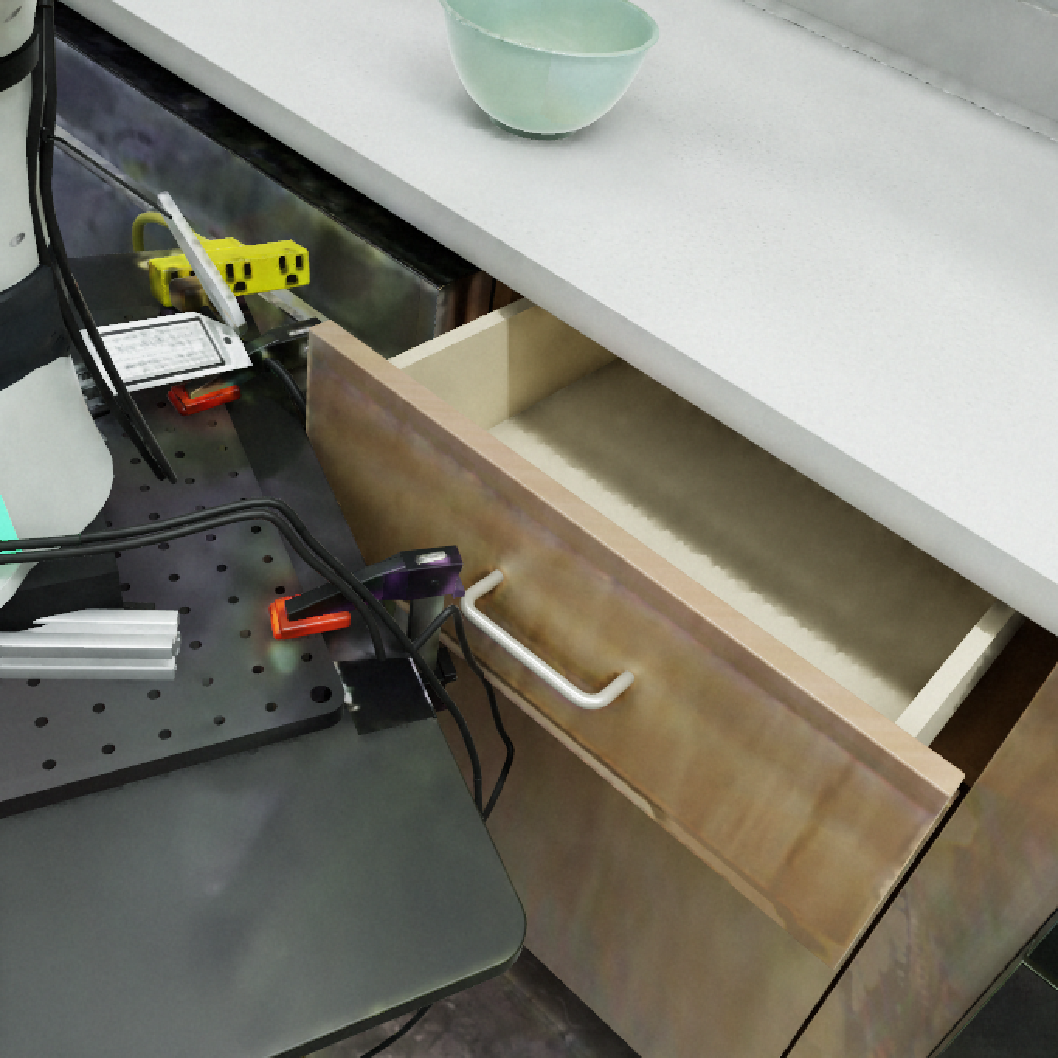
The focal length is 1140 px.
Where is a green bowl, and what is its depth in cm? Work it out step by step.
Pixel: (570, 72)
Edges: (451, 56), (644, 56)
Size in pixels = 644 − 451 = 193 px
Real size ≈ 14.3 cm
Depth = focal length × real size / size in pixels = 1140 × 14.3 / 193 = 84.5 cm
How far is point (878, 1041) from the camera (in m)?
0.884
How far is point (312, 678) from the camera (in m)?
0.587
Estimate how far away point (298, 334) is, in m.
0.753
